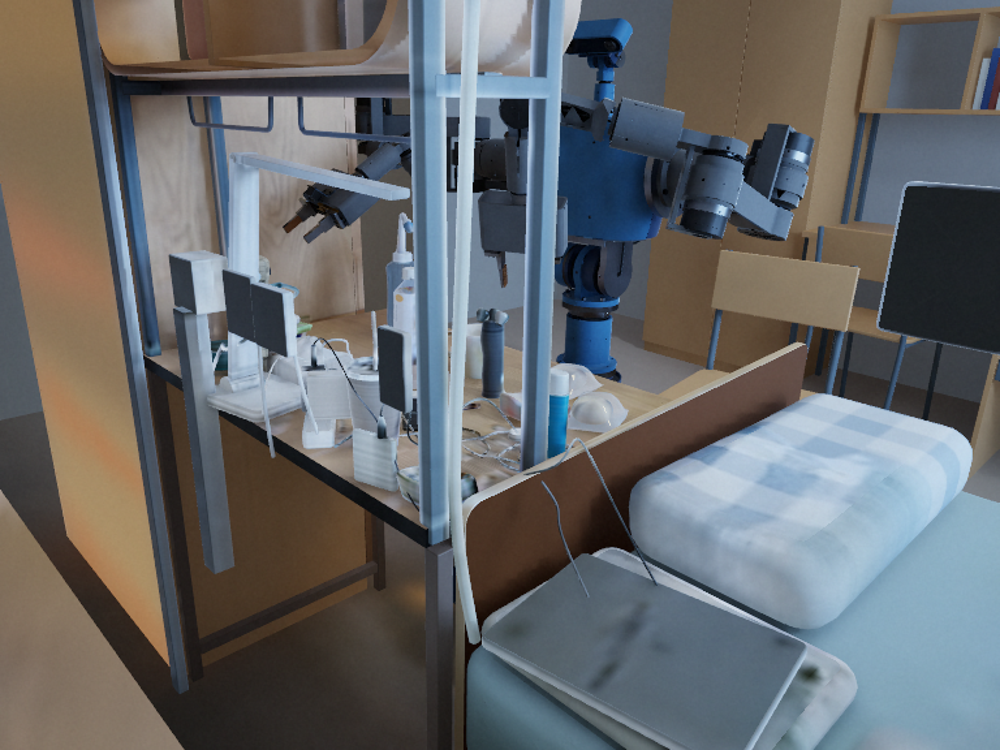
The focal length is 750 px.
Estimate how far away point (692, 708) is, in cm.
72.2
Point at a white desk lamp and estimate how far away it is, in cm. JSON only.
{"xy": [241, 235], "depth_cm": 110.2}
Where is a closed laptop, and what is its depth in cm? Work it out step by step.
Pixel: (603, 662)
Opposite edges: (518, 605), (774, 710)
Span in the image = √((774 - 518)² + (710 - 605)²) = 277 px
True span ≈ 28.6 cm
Distance = focal length · true span / span in the image = 750 · 28.6 / 277 = 77.4 cm
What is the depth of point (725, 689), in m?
0.747
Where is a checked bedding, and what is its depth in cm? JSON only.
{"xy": [777, 511], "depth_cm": 96.7}
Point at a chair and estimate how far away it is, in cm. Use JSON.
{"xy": [776, 280], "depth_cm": 220.1}
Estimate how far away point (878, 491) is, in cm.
101.1
